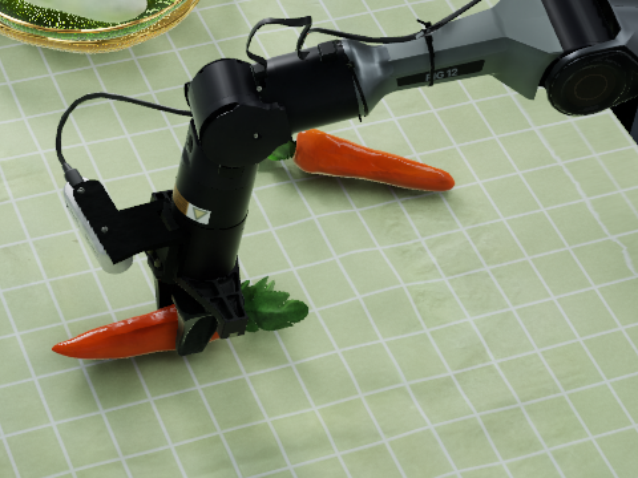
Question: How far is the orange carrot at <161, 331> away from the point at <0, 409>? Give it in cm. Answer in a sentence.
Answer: The point at <0, 409> lies at a distance from the orange carrot at <161, 331> of about 14 centimetres.

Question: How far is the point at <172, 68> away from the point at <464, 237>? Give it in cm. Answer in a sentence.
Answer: The point at <464, 237> lies at a distance from the point at <172, 68> of about 32 centimetres.

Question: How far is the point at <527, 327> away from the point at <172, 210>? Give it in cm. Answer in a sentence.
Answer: The point at <172, 210> lies at a distance from the point at <527, 327> of about 33 centimetres.

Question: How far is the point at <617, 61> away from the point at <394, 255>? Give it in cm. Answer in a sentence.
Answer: The point at <394, 255> lies at a distance from the point at <617, 61> of about 34 centimetres.

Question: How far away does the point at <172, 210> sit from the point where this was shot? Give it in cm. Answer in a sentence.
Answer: Looking through the camera, the point at <172, 210> is about 151 centimetres away.

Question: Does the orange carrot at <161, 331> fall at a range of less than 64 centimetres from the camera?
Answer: No

